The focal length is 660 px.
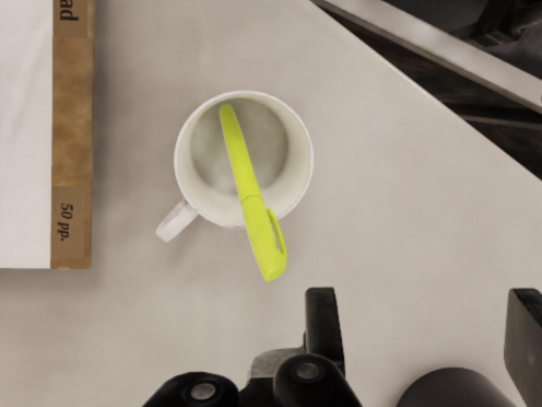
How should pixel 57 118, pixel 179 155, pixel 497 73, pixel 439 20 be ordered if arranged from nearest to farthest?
pixel 179 155
pixel 57 118
pixel 497 73
pixel 439 20

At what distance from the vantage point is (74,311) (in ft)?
1.406

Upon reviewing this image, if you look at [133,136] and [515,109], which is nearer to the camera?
[133,136]

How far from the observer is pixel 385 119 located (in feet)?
1.388

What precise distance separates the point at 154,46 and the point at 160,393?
1.049 ft

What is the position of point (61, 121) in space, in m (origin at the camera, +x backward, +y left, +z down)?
(-0.372, 0.117, -0.046)

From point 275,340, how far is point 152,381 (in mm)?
84

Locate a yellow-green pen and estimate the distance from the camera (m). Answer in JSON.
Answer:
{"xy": [239, 166], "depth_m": 0.361}

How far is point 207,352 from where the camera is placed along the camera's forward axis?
1.447 feet

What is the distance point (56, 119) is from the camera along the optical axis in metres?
0.372

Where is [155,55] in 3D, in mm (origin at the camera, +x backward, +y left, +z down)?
(-405, 71, -91)

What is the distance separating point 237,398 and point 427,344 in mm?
361

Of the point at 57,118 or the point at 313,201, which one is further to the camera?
the point at 313,201

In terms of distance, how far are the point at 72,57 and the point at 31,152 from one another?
0.191 feet

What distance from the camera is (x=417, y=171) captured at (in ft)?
1.414

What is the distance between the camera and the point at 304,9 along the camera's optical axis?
16.01 inches

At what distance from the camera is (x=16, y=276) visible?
0.422 metres

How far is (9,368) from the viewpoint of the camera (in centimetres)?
43.2
